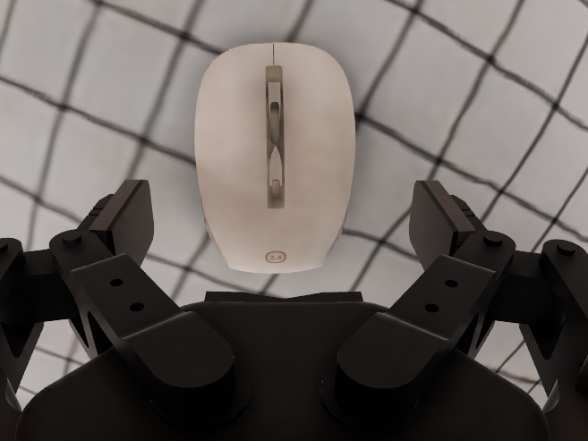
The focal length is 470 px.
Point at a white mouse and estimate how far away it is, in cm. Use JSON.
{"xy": [294, 123], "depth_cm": 16.1}
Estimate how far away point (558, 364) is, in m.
0.081
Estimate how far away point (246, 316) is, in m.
0.083
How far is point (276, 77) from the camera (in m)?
0.164
